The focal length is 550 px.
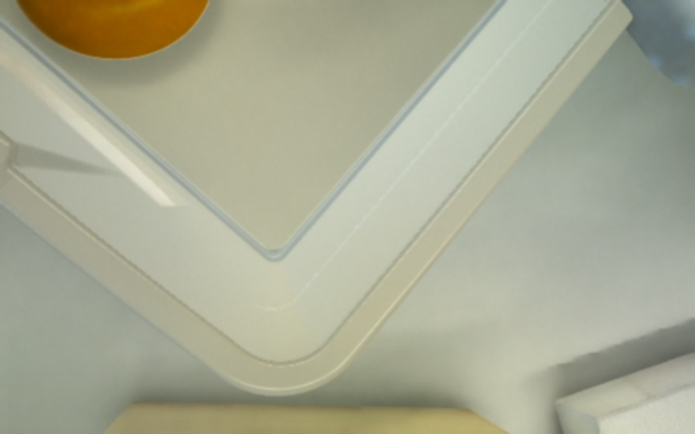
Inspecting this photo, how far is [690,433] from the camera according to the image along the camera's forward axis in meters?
0.203

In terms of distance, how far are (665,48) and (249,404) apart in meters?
0.171

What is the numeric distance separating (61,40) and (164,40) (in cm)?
3.5

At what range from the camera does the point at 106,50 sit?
19.7 cm

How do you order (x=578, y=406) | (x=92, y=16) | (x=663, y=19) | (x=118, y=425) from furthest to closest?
(x=578, y=406) > (x=92, y=16) > (x=118, y=425) > (x=663, y=19)

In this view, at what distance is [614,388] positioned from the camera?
22.1cm

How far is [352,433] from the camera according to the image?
0.571 feet

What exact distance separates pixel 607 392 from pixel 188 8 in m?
0.217

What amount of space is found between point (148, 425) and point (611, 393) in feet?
0.560

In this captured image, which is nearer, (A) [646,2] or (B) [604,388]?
(A) [646,2]

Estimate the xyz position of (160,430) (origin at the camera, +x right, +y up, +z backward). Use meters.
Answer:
(-0.056, -0.064, -0.165)

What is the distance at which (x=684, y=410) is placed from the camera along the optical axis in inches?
8.03

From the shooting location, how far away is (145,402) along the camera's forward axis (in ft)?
0.650

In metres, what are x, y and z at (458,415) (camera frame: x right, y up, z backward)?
(0.041, -0.074, -0.206)

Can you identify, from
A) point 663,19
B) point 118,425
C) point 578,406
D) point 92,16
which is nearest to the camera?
point 663,19

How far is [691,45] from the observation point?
110mm

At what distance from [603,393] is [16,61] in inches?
9.43

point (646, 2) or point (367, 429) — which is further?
point (367, 429)

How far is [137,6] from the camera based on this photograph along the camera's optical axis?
0.191m

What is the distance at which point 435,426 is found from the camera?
188 mm

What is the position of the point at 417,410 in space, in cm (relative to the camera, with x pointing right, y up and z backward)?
(2.7, -7.4, -21.1)

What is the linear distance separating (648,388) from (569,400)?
0.095ft
